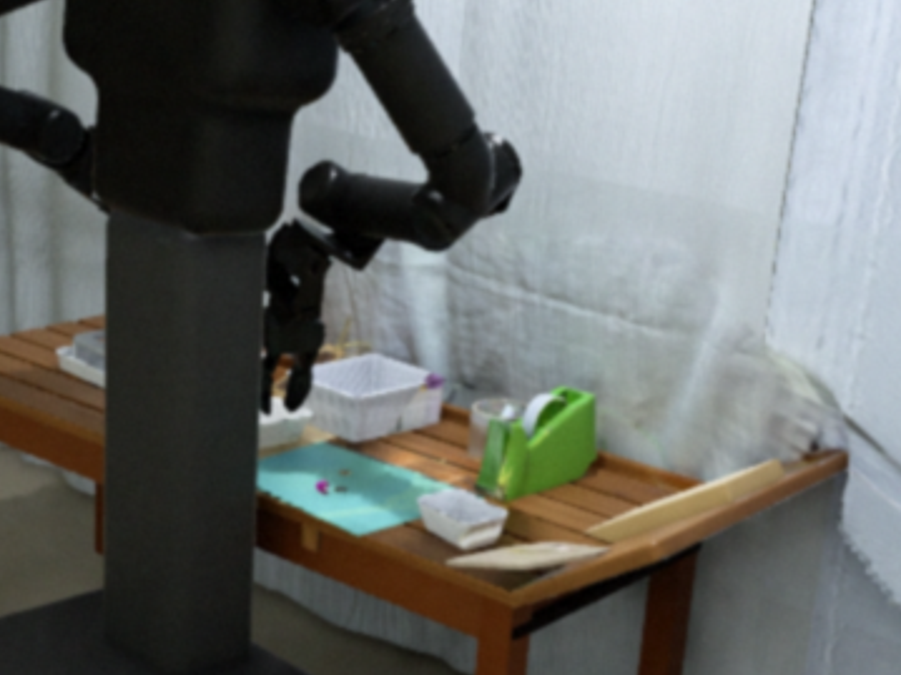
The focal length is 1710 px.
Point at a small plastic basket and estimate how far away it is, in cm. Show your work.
Location: (458, 528)
Edge pixels: (418, 497), (498, 536)
Span in pixels = sqrt((498 - 418)^2 + (536 - 497)^2) = 89 px
True span ≈ 11.4 cm
Distance from the camera = focal length * true span / span in pixels = 1710 * 11.4 / 89 = 219.0 cm
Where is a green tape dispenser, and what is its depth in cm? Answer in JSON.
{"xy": [530, 460], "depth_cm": 230.9}
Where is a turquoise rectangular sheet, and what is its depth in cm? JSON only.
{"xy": [357, 508], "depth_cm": 222.8}
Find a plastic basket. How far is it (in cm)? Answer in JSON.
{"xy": [367, 410], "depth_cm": 247.1}
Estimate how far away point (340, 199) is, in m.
2.152
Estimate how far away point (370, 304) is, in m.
2.654
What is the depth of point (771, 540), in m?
2.301
